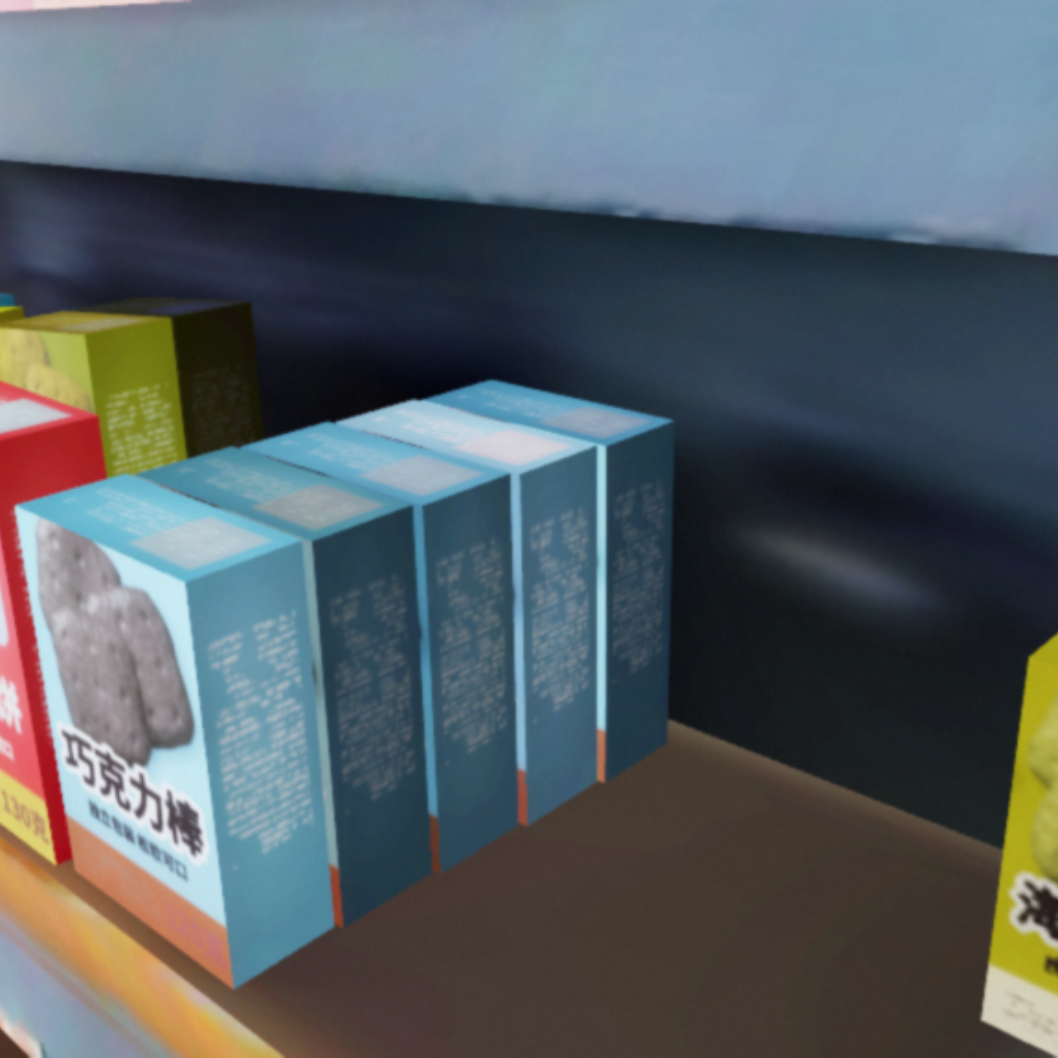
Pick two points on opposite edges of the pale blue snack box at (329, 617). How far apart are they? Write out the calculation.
True span ≈ 14.2 cm
Edge pixels: (256, 453), (429, 839)
Apparent span = √((429 - 256)² + (839 - 453)²) = 423 px
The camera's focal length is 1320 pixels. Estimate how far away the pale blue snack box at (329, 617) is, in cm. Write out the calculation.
Depth = focal length · true span / apparent span = 1320 · 14.2 / 423 = 44.3 cm
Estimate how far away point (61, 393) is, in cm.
54.7
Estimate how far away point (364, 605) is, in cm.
40.0
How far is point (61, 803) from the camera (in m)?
0.46
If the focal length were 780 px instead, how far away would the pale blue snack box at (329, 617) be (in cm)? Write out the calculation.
Depth = focal length · true span / apparent span = 780 · 14.2 / 423 = 26.2 cm
